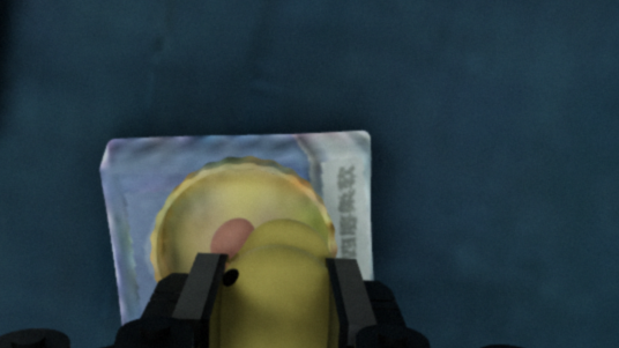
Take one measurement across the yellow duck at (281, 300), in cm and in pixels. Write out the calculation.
Physical size ≈ 2.2 cm
Edge pixels: (221, 299), (328, 301)
Size in the image = √((328 - 221)² + (301 - 299)²) = 107 px
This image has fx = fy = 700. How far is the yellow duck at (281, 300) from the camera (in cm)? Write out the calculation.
Distance from the camera = focal length × physical size / size in the image = 700 × 2.2 / 107 = 14.4 cm
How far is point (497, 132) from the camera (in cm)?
20.7
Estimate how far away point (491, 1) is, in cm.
19.6
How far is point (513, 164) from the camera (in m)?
0.21
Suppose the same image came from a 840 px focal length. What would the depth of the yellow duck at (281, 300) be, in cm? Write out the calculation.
Distance from the camera = focal length × physical size / size in the image = 840 × 2.2 / 107 = 17.3 cm
